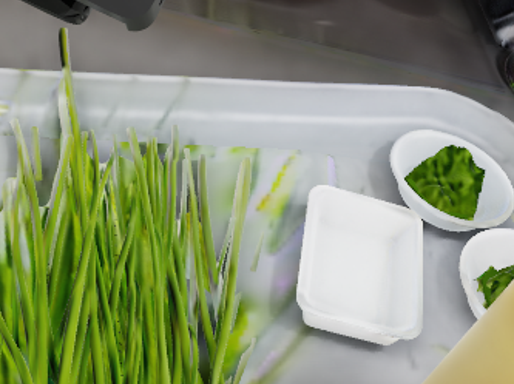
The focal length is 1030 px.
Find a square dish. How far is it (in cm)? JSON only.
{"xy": [371, 275], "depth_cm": 50.9}
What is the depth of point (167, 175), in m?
0.498
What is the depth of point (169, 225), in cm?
47.3
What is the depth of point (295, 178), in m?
0.543
